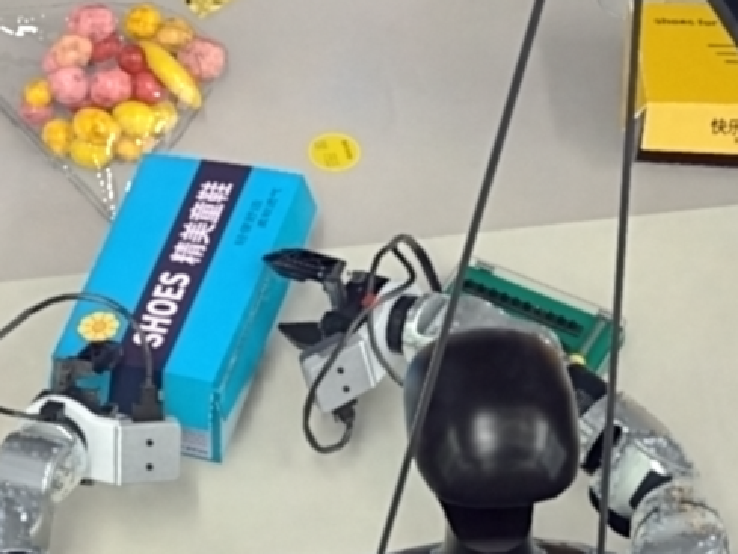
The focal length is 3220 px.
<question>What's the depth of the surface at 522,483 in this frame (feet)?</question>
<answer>6.7 feet</answer>
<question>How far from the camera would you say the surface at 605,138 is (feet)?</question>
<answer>9.3 feet</answer>
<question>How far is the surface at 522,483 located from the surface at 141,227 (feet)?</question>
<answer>2.2 feet</answer>
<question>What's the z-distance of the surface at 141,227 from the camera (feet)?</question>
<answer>8.6 feet</answer>
